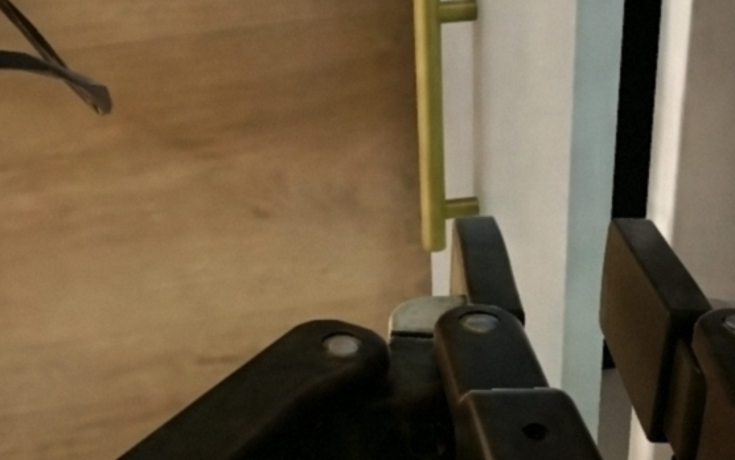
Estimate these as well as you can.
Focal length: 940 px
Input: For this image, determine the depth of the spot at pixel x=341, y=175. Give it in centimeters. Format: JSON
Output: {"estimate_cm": 72}
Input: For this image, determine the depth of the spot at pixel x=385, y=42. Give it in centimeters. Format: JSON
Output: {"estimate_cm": 68}
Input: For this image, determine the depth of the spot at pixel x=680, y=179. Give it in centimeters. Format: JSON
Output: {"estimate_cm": 29}
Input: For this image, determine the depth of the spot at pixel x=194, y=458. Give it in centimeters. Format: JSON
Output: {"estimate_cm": 9}
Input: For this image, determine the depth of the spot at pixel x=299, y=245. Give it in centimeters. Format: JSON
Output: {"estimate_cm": 74}
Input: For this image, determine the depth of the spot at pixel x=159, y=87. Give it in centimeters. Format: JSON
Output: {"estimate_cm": 67}
